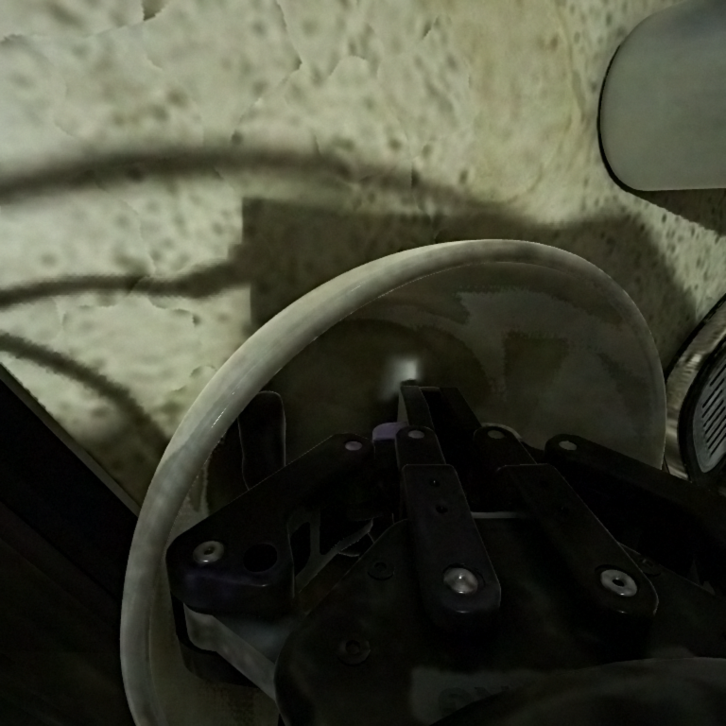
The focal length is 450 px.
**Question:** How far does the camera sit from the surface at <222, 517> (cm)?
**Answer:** 9.1 centimetres

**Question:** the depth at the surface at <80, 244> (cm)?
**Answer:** 12.5 centimetres

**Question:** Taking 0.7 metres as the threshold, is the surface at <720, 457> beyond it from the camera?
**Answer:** No

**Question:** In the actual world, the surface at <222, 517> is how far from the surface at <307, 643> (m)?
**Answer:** 0.032 metres

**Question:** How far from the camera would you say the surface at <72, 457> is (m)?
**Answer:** 0.188 metres

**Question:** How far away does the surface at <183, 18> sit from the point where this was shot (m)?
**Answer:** 0.122 metres

